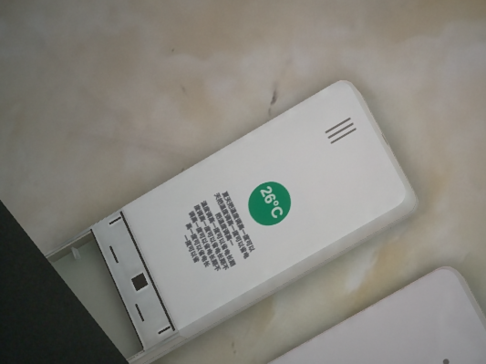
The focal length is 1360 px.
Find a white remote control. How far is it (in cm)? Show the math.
Location: (343, 179)
Endpoints: (196, 164), (272, 293)
Size in the image = √((272 - 196)² + (293 - 164)²) = 150 px
Actual size ≈ 5.4 cm
Distance = focal length · actual size / size in the image = 1360 · 5.4 / 150 = 49.0 cm
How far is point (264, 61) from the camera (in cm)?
50.8
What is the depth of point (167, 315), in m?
0.48
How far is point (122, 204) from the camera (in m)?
0.51
